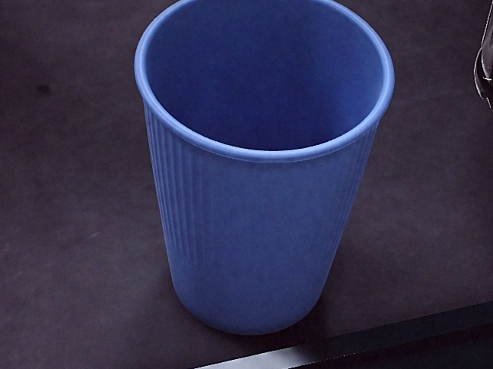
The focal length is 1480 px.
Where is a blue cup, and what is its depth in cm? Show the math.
Location: (268, 191)
Endpoints: (152, 167), (364, 167)
Size in pixels = 364 - 152 = 212 px
Real size ≈ 7.0 cm
Depth = focal length * real size / size in pixels = 1480 * 7.0 / 212 = 48.9 cm
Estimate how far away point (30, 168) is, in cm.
58.6
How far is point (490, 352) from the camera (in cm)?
53.6
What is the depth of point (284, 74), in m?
0.525
